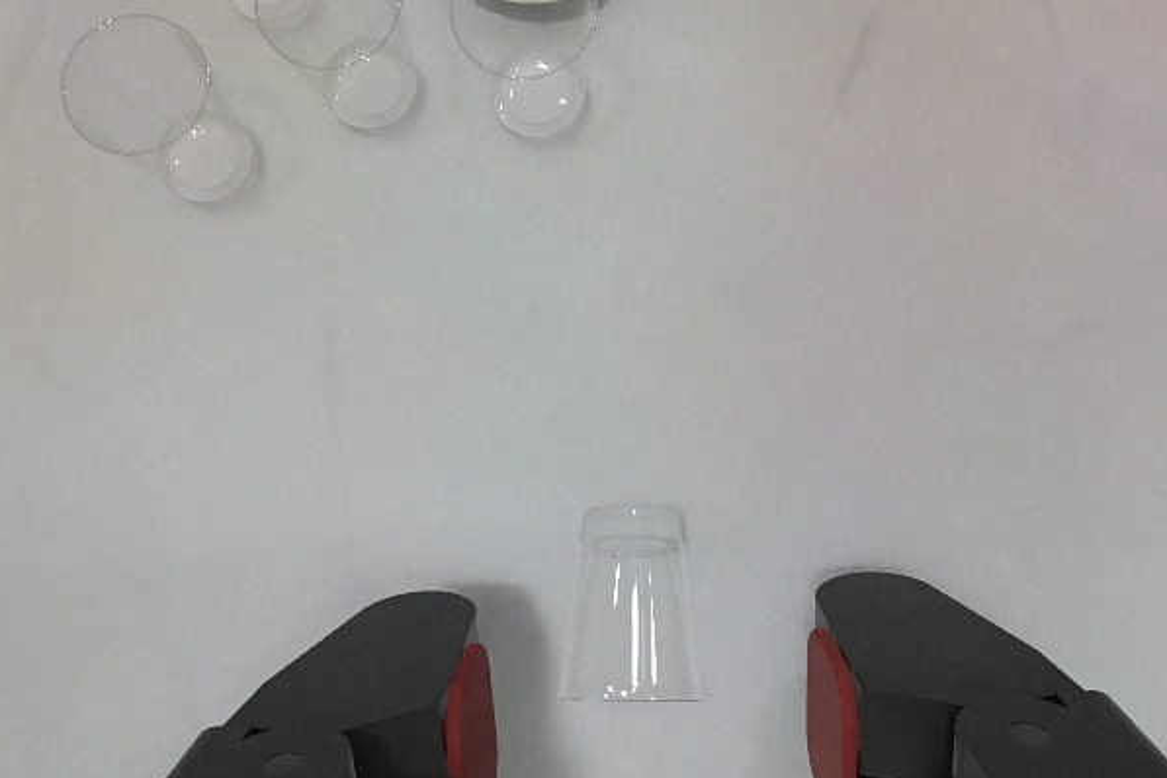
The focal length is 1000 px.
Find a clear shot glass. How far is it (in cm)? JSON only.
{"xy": [634, 636], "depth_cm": 22.2}
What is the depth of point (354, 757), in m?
0.167
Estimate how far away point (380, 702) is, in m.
0.173
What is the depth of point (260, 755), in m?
0.157
